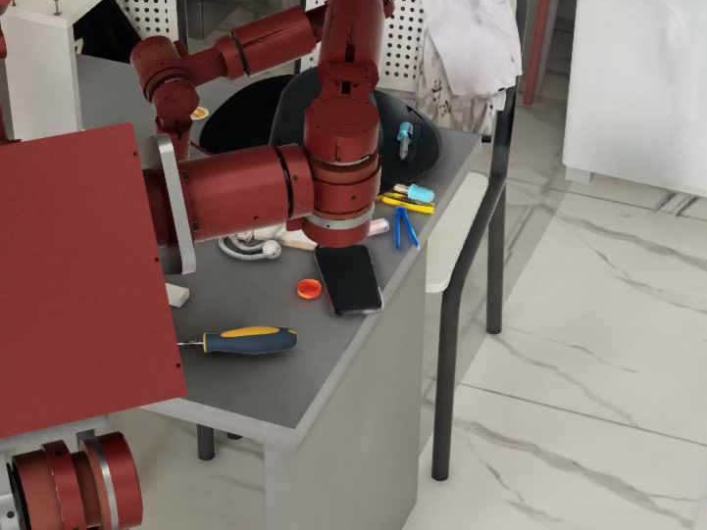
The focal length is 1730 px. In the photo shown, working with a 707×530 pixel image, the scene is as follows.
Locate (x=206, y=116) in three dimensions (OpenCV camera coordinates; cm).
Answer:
(-24.9, -25.3, 293.6)

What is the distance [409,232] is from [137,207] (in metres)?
0.855

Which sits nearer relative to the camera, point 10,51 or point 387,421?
point 10,51

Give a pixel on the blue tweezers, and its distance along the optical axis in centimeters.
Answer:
(402, 212), 268.6 centimeters

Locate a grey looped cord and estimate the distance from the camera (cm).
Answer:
[271, 248], 258.1 cm

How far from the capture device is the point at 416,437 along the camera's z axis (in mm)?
3155

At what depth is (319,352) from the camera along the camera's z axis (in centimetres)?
241.5

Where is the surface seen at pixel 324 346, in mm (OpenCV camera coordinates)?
(-41, 114, 2426)

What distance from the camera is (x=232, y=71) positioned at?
7.177ft

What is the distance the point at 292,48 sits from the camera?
219.6 cm

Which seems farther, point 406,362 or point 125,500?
point 406,362

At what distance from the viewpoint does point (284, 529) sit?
8.458ft

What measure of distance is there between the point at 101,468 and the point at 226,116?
44.99 inches

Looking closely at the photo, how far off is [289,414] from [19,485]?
47.4 cm

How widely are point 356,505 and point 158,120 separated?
0.934 m

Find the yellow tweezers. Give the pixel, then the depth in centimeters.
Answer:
(381, 198), 272.4 centimeters

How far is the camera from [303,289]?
8.308 feet

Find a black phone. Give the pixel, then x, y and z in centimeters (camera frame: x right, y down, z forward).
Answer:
(343, 283), at (-1.4, 2.7, 253.3)

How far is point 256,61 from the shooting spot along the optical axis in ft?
7.176

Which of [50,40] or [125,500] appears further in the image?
[50,40]

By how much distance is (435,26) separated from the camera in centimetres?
330.0
